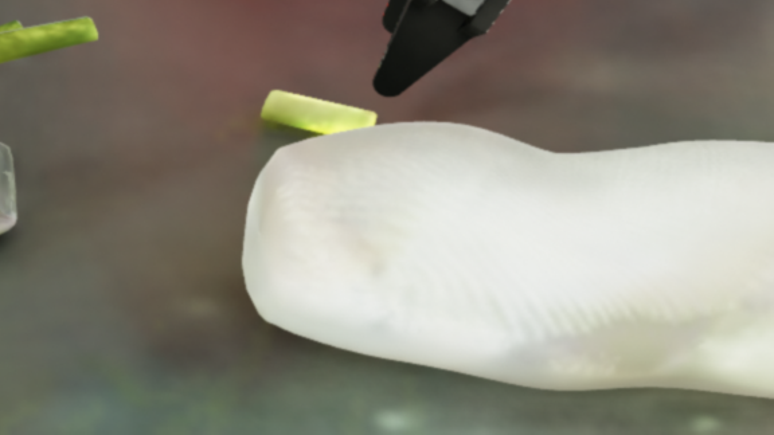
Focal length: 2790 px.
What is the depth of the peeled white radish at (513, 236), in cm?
66.0
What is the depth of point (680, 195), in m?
0.65
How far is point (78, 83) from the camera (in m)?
0.74
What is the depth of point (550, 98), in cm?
78.4
